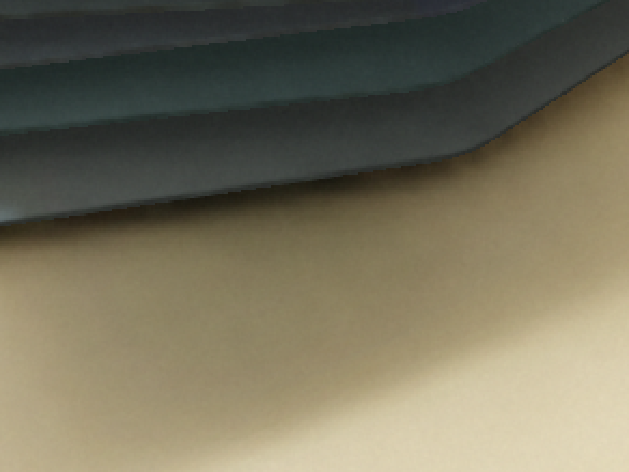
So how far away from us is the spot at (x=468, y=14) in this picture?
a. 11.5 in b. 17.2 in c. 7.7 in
c
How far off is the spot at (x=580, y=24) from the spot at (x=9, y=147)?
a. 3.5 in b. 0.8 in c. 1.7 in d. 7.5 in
a
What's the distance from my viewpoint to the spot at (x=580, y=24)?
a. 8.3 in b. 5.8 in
a
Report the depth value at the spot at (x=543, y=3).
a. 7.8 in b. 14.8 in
a
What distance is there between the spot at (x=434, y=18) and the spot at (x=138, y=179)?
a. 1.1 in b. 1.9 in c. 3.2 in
b
